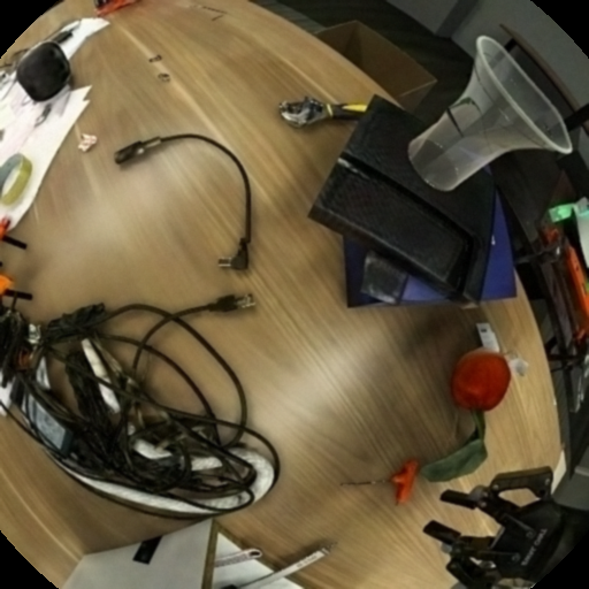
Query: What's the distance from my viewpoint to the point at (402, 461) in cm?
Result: ~25.3 cm
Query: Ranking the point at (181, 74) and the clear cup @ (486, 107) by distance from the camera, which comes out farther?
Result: The point at (181, 74)
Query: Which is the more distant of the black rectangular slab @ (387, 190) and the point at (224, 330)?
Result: The point at (224, 330)
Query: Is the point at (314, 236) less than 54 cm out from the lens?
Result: Yes
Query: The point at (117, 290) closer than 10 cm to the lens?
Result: No
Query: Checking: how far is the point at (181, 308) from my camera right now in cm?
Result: ~23.7 cm
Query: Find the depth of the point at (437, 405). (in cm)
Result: ~26.8 cm
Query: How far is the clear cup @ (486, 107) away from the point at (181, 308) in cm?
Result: ~28.1 cm
